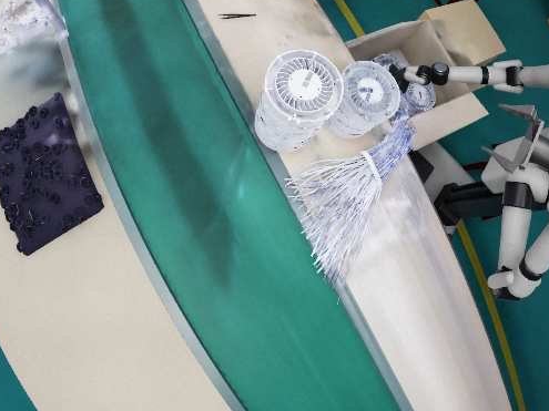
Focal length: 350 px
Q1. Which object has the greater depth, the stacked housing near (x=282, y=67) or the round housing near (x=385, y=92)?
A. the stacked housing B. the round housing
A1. B

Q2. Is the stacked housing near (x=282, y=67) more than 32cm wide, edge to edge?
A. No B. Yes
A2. A

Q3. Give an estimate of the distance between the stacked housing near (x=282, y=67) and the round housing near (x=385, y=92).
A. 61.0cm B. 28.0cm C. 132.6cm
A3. B

